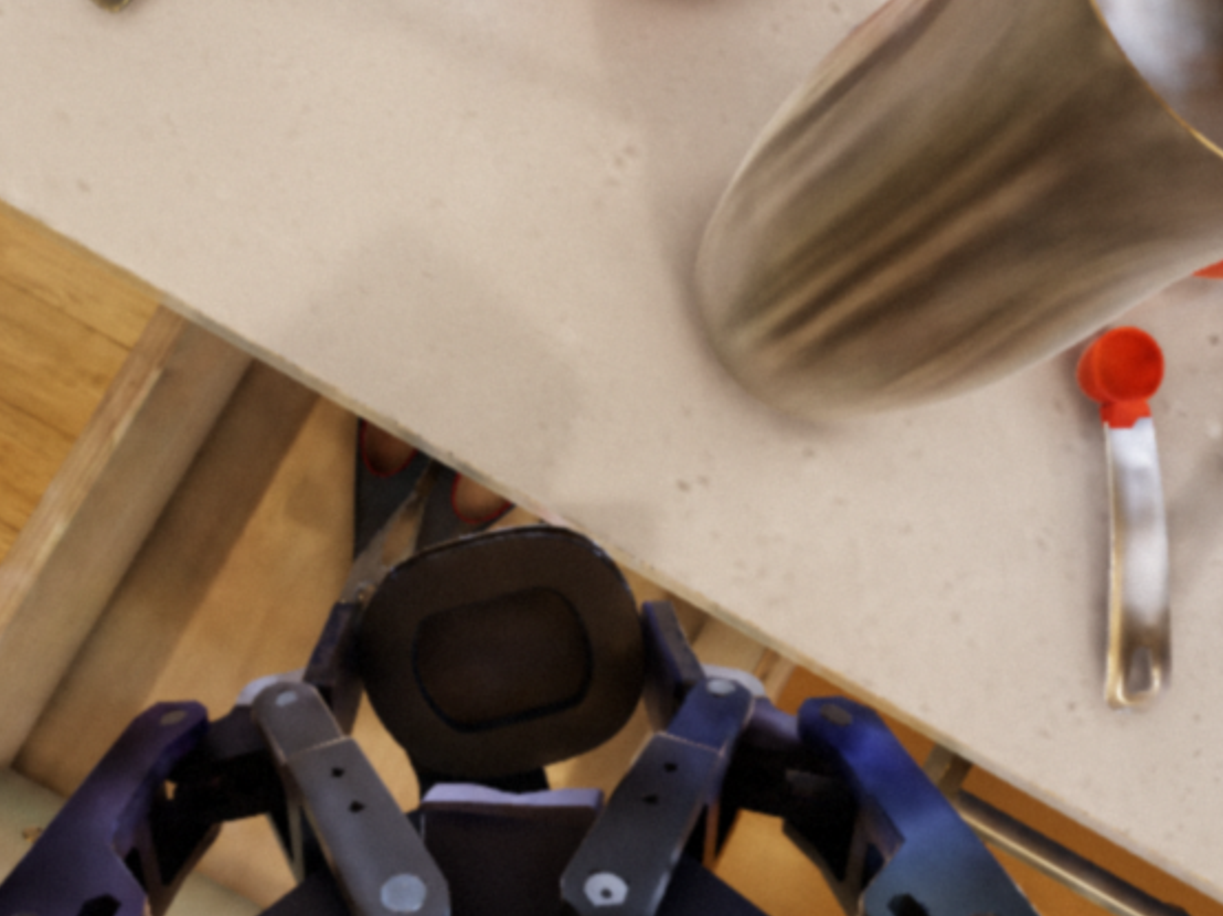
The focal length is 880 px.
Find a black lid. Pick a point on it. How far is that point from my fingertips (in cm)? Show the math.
Where the fingertips would meet: pixel (502, 628), depth ~ 21.3 cm
Black lid: pixel (460, 678), depth ~ 19.8 cm
Ahead = object depth - fingertip depth = 19.8 - 21.3 = -1.5 cm
Right of the fingertips ~ -1.0 cm
Down from the fingertips ~ 1.0 cm
Total distance = sqrt(ahead**2 + right**2 + down**2) = sqrt((-1.5)**2 + (-1.0)**2 + 1.0**2) = 2.1 cm
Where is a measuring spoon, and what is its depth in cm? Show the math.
Pixel: (1120, 387)
Edges: (1118, 326), (1129, 714)
Span in pixels = sqrt((1129 - 1118)**2 + (714 - 326)**2) = 388 px
True span ~ 11.5 cm
Distance = focal length * true span / span in pixels = 880 * 11.5 / 388 = 26.1 cm
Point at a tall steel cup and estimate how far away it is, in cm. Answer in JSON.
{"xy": [983, 186], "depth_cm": 13.7}
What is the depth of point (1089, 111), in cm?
11.0
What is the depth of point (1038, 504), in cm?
26.4
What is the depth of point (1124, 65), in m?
0.101
